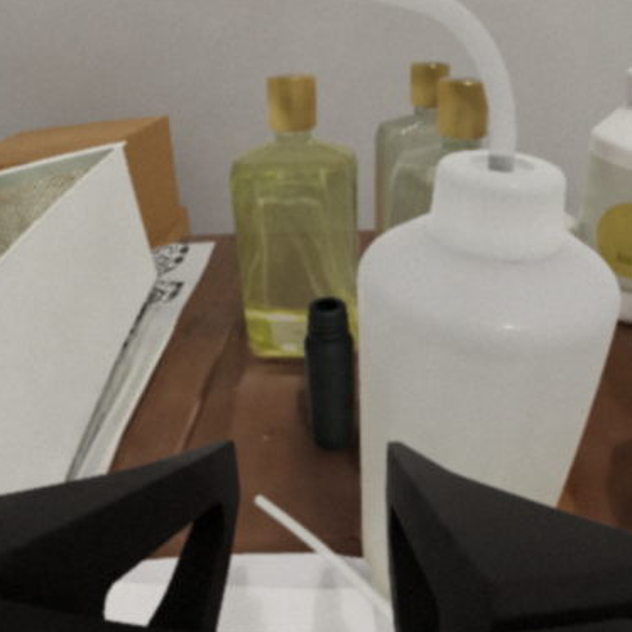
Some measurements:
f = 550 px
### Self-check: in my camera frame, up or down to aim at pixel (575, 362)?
up

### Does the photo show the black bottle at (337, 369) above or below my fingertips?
above

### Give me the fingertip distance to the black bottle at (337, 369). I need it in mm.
140 millimetres

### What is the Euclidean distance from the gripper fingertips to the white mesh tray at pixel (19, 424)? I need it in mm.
180 millimetres

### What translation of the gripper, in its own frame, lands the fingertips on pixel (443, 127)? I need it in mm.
right 54 millimetres / up 78 millimetres / forward 190 millimetres

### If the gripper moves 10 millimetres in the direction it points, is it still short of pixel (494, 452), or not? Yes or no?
yes

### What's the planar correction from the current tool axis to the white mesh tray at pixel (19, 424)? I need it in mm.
left 145 millimetres / down 47 millimetres

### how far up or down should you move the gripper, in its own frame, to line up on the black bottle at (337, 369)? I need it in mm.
down 33 millimetres

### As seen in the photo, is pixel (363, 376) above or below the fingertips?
above

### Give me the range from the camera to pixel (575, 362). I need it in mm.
126 millimetres

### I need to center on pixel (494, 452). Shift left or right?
right

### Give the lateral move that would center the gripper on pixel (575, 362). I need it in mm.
right 62 millimetres

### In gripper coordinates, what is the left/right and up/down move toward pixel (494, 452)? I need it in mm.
right 45 millimetres / down 10 millimetres

